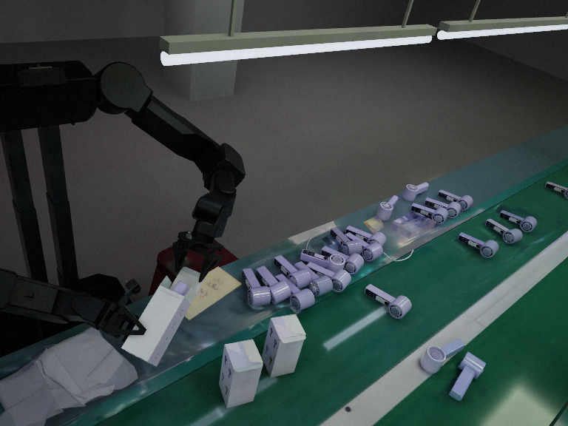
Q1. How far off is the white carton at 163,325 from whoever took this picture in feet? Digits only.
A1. 3.4

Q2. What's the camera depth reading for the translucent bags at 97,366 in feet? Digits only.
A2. 3.5

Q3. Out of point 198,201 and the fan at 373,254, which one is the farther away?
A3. fan at 373,254

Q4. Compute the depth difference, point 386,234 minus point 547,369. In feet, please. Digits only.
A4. 1.4

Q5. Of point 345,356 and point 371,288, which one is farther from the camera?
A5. point 371,288

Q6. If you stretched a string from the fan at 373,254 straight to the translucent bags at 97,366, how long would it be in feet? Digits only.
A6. 3.2

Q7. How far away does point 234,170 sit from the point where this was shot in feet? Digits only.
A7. 4.2

